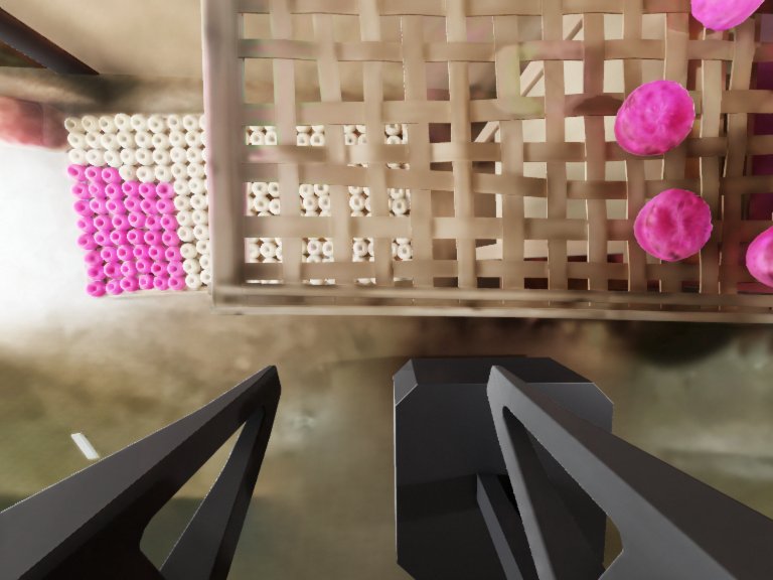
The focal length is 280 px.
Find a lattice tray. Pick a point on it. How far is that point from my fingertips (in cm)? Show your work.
Where the fingertips would meet: pixel (384, 378), depth ≈ 11.2 cm
Lattice tray: pixel (234, 254), depth ≈ 25.1 cm
Ahead = object depth − fingertip depth = 25.1 − 11.2 = 13.9 cm
Right of the fingertips ≈ -13.7 cm
Down from the fingertips ≈ -6.7 cm
Straight-line distance = √(ahead² + right² + down²) = √(13.9² + (-13.7)² + (-6.7)²) = 20.6 cm
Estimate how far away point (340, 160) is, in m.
0.26
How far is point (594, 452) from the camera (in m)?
0.06
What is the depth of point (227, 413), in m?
0.08
